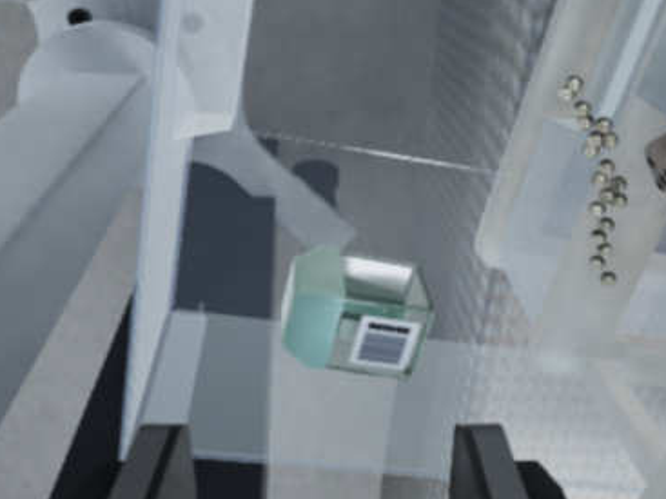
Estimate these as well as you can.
> Is the metal bead chain located at <607, 193> still farther away than 33mm along the line the tool tip is pointing?
yes
> Can you tell me the distance from the gripper's fingers to the small clear teal block located at <381, 287>? Reply in plain English.
60mm away.
> Estimate the left/right move needed to align the gripper with the metal bead chain located at <607, 193>. Reply in plain English.
Close to 74mm right.
